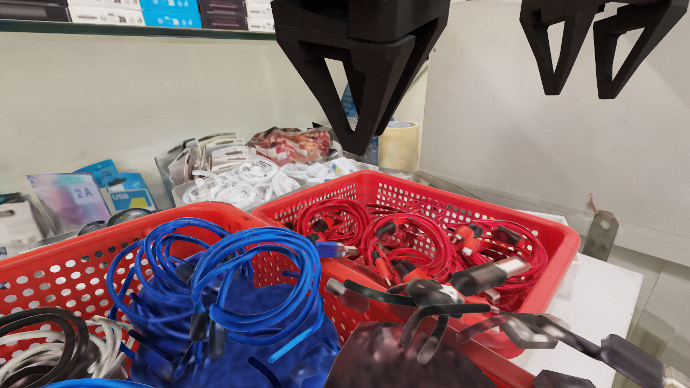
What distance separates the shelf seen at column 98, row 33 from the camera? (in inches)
10.8 inches

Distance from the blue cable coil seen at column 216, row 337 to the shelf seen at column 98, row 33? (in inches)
11.1 inches

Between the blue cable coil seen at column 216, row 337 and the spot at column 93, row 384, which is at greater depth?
the blue cable coil seen at column 216, row 337

